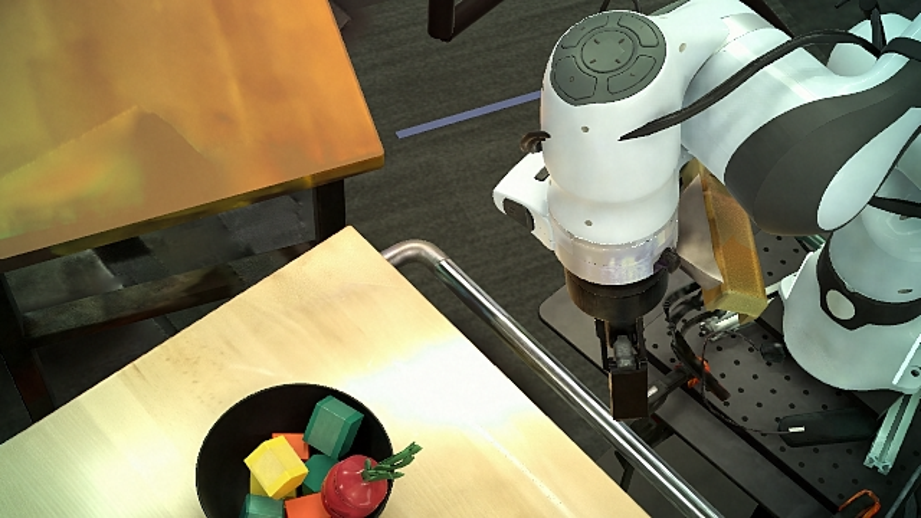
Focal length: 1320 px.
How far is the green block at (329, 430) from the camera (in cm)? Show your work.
True size ≈ 4.7 cm
Edges: (320, 450), (344, 403)
Size in the image = sqrt((344 - 320)^2 + (450 - 403)^2) = 53 px
Depth = focal length * true size / size in the image = 1320 * 4.7 / 53 = 117.1 cm
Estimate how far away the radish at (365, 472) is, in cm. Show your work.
True size ≈ 4.4 cm
Edges: (347, 457), (387, 491)
Size in the image = sqrt((387 - 347)^2 + (491 - 457)^2) = 52 px
Depth = focal length * true size / size in the image = 1320 * 4.4 / 52 = 111.7 cm
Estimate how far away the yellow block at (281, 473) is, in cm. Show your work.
True size ≈ 5.0 cm
Edges: (260, 445), (293, 489)
Size in the image = sqrt((293 - 260)^2 + (489 - 445)^2) = 55 px
Depth = focal length * true size / size in the image = 1320 * 5.0 / 55 = 120.0 cm
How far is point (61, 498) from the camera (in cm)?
118.5
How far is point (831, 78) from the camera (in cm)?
79.4
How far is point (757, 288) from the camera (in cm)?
89.5
